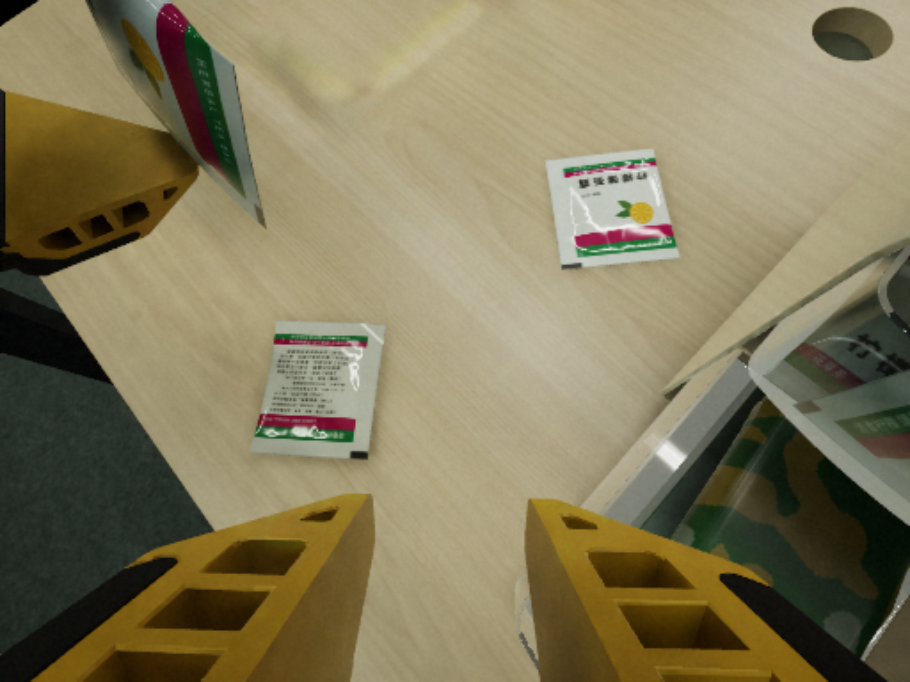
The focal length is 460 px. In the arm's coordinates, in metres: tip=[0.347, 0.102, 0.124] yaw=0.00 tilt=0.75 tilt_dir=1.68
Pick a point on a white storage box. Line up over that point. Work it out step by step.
White storage box: at (781, 341)
Going straight down, the gripper lands at: (484, 504)
Offset right in the image ≈ 0.091 m
Offset up in the image ≈ 0.048 m
Image right, in the arm's axes = (cos(yaw), sin(yaw)) = (cos(0.00), sin(0.00)) = (1.000, 0.000)
Image up, in the arm's axes = (-sin(yaw), cos(yaw)) = (0.000, 1.000)
Move = offset right × image right + offset up × image up = 0.091 × (1.000, 0.000) + 0.048 × (0.000, 1.000) = (0.091, 0.048) m
New position = tip + move = (0.347, 0.102) + (0.091, 0.048) = (0.438, 0.150) m
Distance to move = √(0.091² + 0.048²) = 0.103 m
Already lined up (within 0.02 m)? 0.103 ≥ 0.02, so no
